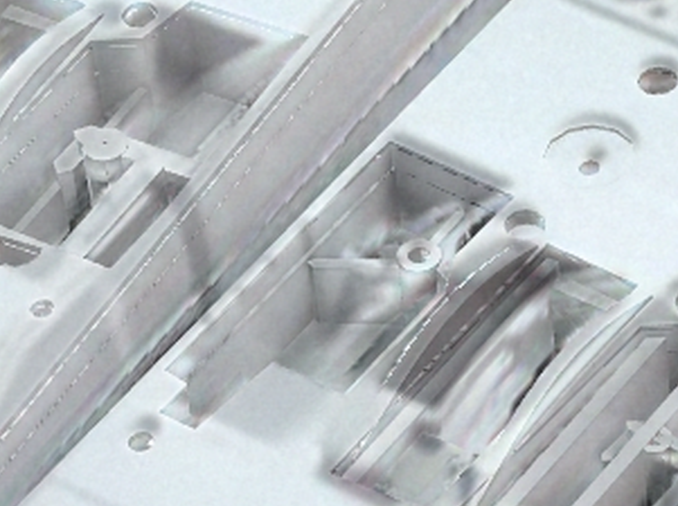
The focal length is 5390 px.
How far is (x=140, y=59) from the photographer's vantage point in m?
0.70

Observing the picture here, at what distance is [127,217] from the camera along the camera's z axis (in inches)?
26.72

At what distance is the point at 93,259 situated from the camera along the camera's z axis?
67.5 centimetres

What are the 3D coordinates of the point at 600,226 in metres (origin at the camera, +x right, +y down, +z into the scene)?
(0.033, -0.003, 0.672)

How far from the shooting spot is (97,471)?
65.1cm

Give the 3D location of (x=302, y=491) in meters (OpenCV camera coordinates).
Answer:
(-0.004, 0.029, 0.645)

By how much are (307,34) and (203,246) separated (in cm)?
3.3

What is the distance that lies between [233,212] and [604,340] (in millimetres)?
56

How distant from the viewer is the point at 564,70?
69.2 cm

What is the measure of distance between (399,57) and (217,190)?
4.4 cm

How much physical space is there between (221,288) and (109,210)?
0.065 ft

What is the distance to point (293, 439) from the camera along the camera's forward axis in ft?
2.14

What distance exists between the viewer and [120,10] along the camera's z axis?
701 mm

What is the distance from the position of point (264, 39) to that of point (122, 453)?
0.232 ft

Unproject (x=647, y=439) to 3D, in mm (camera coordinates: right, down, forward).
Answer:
(37, 22, 648)

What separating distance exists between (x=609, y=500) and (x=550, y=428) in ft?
0.04

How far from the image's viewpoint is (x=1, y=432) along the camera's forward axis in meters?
0.65

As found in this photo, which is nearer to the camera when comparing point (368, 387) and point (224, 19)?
point (368, 387)

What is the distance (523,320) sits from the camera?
0.67m
